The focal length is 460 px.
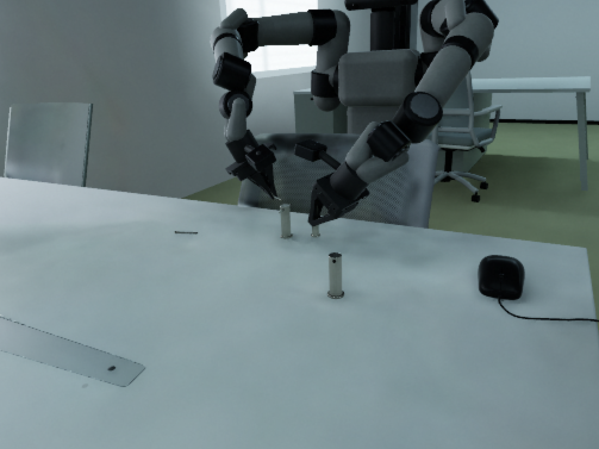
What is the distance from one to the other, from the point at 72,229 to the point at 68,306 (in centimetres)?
37.6

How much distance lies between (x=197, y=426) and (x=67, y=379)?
7.22 inches

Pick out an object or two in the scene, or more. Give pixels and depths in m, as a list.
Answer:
- tall silver metal pin (335, 281): 0.659 m
- black computer mouse (493, 278): 0.656 m
- table cable cover lid (86, 356): 0.557 m

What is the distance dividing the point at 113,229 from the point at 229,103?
38.2cm

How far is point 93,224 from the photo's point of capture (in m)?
1.025

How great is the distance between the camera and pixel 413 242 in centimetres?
85.0

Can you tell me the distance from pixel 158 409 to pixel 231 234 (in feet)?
1.611

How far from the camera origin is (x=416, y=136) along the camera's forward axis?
0.732m

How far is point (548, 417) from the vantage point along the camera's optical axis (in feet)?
1.453

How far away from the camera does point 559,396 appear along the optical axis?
46.9cm

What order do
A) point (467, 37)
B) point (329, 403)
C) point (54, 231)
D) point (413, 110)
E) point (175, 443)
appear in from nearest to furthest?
point (175, 443) < point (329, 403) < point (413, 110) < point (467, 37) < point (54, 231)

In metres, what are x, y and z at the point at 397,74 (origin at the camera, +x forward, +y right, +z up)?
(1.117, 0.235, 0.361)

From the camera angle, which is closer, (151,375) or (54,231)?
(151,375)

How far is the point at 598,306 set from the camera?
1986 millimetres

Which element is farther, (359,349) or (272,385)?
(359,349)

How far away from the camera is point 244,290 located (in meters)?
0.705

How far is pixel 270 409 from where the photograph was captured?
0.465 metres

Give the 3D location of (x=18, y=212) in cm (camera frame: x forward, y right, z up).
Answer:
(113.6, -70.5, 3.0)
